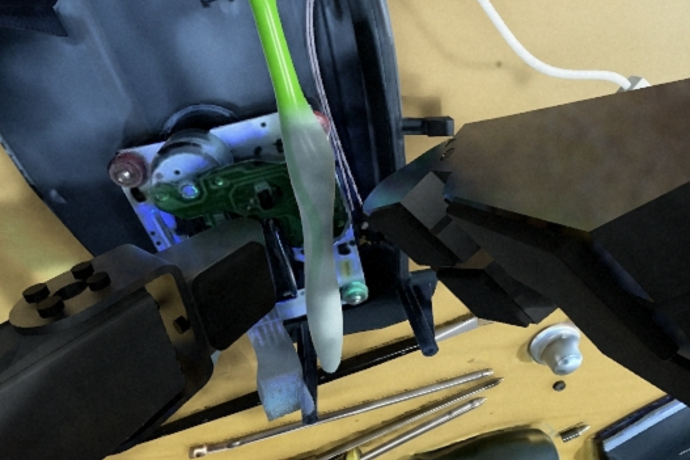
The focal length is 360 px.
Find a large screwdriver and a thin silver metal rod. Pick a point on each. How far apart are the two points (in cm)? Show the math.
Large screwdriver: pixel (538, 455), depth ≈ 26.1 cm
Thin silver metal rod: pixel (393, 399), depth ≈ 23.3 cm
Difference across the image ≈ 12.4 cm
Depth difference = 26.1 - 23.3 = 2.8 cm
Total distance = √(difference across the image² + depth difference²) = √(12.4² + 2.8²) = 12.7 cm
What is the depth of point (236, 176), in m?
0.106
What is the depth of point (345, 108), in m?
0.130
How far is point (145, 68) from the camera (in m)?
0.120
